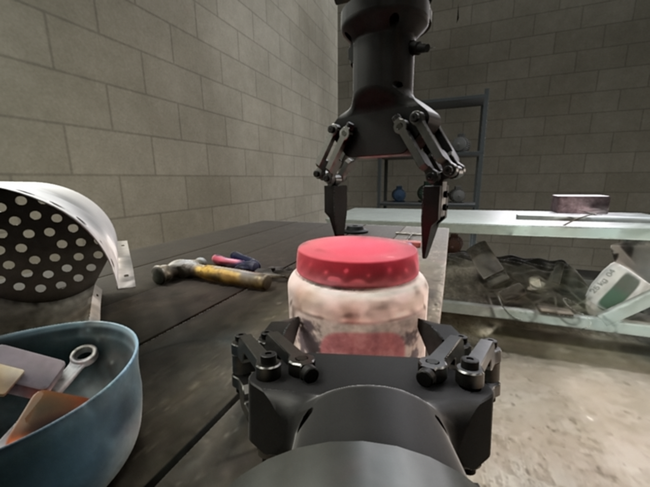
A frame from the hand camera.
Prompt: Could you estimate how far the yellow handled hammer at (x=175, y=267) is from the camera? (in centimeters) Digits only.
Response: 54.7

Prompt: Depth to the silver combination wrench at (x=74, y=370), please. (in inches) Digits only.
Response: 8.6

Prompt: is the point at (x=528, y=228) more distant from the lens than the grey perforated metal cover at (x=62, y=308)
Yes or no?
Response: Yes

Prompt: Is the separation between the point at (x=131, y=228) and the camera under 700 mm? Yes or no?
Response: No

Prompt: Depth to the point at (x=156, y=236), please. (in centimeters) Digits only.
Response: 167.7

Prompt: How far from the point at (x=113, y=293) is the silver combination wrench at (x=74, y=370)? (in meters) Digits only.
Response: 0.320

